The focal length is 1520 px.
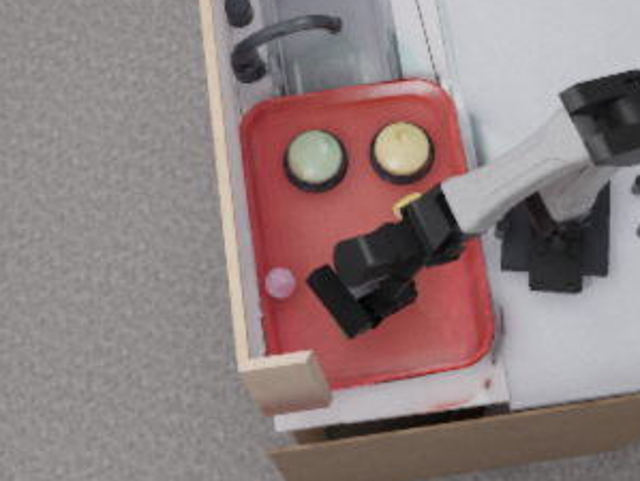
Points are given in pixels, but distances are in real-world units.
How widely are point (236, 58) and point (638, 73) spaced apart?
1.959ft

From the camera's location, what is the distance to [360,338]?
6.611ft

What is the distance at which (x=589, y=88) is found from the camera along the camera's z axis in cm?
163.5

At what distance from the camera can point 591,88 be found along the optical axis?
64.41 inches

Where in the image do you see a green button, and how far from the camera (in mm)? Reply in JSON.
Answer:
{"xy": [320, 154], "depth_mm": 2037}

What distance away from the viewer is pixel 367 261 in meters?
1.743

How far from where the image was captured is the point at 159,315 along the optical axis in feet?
9.179

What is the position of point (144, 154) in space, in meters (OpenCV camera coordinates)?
(-0.334, -0.163, 2.874)

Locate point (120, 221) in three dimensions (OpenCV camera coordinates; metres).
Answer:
(-0.374, -0.036, 2.844)

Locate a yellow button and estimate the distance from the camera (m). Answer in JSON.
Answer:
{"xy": [409, 144], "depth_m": 2.036}

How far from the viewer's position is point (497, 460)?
256.4cm

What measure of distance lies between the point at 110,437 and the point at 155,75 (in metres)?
0.694

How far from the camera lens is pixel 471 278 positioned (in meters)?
2.024

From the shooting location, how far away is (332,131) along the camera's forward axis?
2.086 m

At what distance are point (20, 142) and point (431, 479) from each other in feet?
3.275
